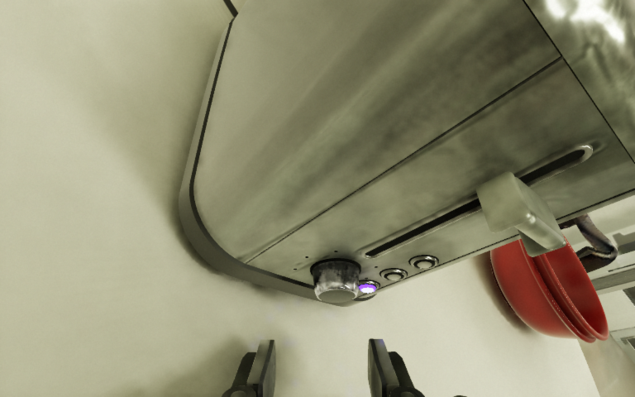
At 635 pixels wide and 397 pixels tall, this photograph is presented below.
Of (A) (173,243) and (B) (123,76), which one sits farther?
(B) (123,76)

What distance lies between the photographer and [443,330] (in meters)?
0.31

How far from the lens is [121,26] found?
0.23m

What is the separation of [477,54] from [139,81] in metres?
0.20

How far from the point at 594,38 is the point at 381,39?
5.1cm

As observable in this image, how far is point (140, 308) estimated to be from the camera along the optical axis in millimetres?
158

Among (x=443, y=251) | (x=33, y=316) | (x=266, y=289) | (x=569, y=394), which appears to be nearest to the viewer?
(x=33, y=316)

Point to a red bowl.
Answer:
(527, 285)

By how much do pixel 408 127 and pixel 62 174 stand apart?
15.6 cm

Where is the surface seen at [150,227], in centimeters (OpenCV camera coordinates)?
(-8.5, 1.5, 17.8)

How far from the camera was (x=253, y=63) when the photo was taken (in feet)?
0.57

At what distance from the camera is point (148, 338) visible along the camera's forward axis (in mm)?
155

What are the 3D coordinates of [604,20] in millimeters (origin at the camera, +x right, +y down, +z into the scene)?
(66, -41, 81)

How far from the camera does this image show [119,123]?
19.4 centimetres

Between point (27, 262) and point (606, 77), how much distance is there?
203 mm

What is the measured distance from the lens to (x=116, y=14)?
229 mm

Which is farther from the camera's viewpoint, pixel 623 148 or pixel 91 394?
pixel 91 394

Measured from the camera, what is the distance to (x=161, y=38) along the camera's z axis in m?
0.25
